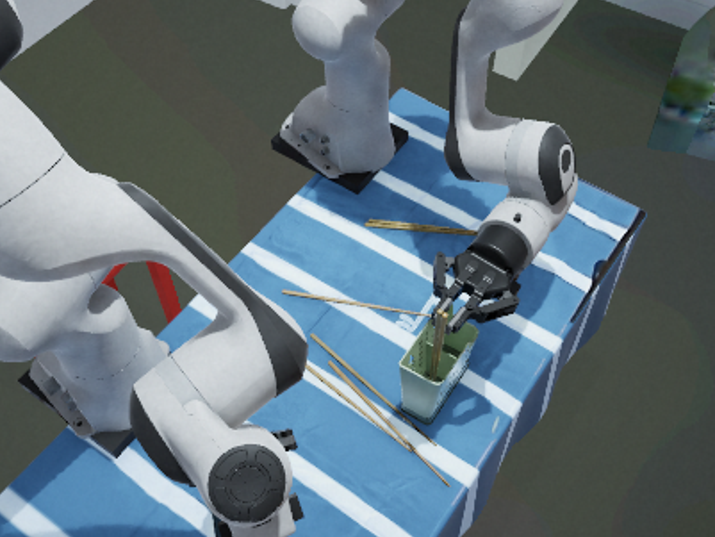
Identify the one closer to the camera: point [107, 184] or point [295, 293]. Point [107, 184].
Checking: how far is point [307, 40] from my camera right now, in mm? Roughly 1165 mm from the viewpoint.
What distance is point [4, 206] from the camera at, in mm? Its depth is about 600 mm.
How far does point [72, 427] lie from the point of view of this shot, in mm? Roughly 1166 mm from the viewpoint.
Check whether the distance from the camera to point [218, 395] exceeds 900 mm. No
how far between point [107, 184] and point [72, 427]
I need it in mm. It's about 617 mm.
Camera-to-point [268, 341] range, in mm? I'd estimate 738 mm.
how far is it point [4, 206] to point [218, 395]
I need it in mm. 249 mm or so.
